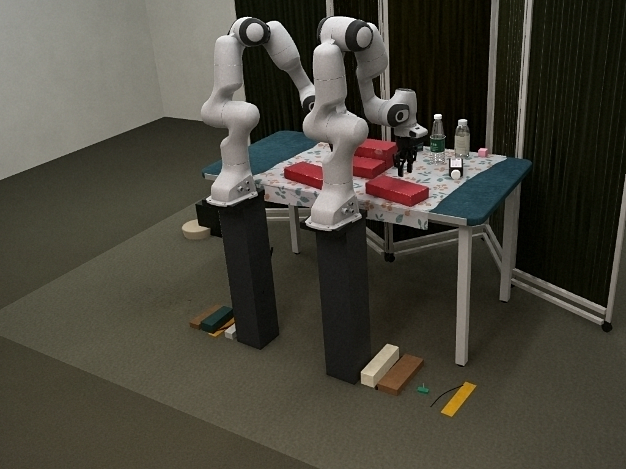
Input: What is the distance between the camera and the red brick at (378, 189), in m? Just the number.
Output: 2.69
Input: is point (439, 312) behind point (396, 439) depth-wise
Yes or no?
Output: Yes.
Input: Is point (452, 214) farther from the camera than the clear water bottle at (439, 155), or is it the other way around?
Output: clear water bottle at (439, 155)
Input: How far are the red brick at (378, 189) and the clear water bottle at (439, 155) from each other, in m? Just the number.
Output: 0.44
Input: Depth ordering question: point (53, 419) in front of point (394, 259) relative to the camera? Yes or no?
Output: Yes.
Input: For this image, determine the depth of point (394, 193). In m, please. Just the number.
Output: 2.63
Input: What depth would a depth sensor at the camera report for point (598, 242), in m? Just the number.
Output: 2.88
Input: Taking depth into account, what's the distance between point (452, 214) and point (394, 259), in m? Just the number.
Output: 1.22
